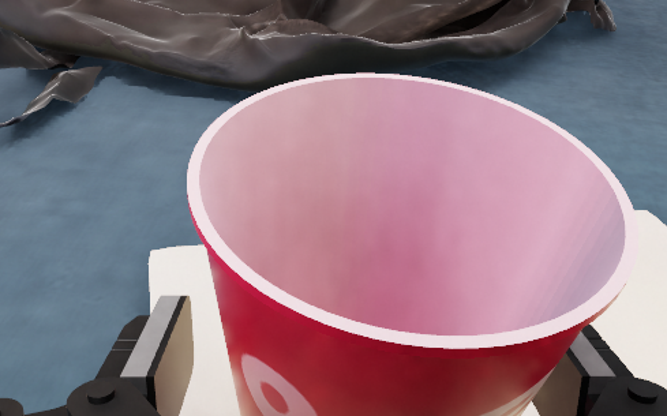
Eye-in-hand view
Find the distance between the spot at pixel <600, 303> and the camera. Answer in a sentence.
Along the camera's viewing axis, the spot at pixel <600, 303> is 9.0 centimeters out.
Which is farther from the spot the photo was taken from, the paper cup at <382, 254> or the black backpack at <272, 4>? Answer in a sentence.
Seen from the camera, of the paper cup at <382, 254> and the black backpack at <272, 4> the further one is the black backpack.
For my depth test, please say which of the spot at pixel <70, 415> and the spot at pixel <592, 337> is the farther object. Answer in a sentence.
Of the two, the spot at pixel <70, 415> and the spot at pixel <592, 337>, the farther is the spot at pixel <592, 337>.
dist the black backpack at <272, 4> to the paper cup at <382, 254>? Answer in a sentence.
The straight-line distance between the black backpack at <272, 4> and the paper cup at <382, 254> is 27.6 centimeters.
